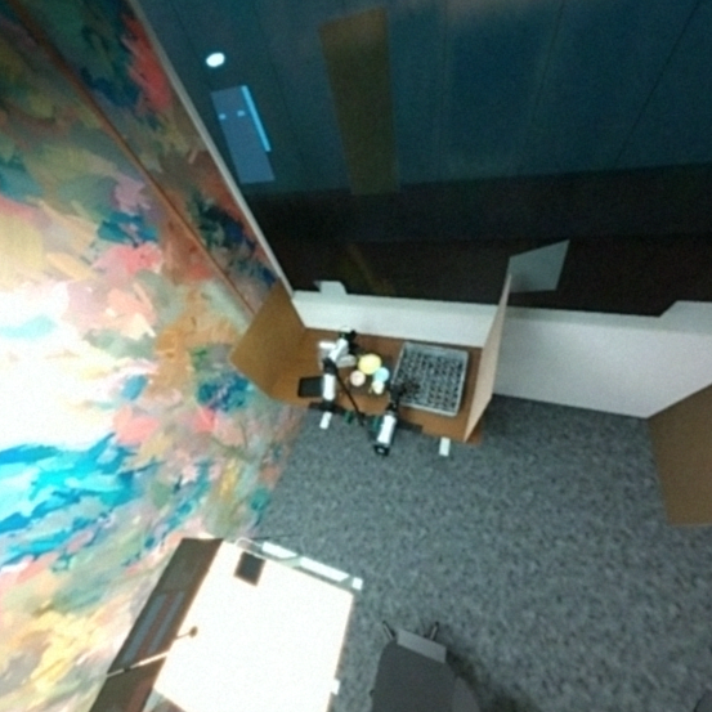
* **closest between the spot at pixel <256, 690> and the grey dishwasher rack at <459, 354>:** The spot at pixel <256, 690>
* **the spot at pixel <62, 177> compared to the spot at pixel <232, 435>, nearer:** The spot at pixel <62, 177>
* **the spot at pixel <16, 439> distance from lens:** 1.00 m
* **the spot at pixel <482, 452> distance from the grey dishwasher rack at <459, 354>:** 1.01 m
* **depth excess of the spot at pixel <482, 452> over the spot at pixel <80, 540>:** 1.24 m
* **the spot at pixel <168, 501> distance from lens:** 1.60 m
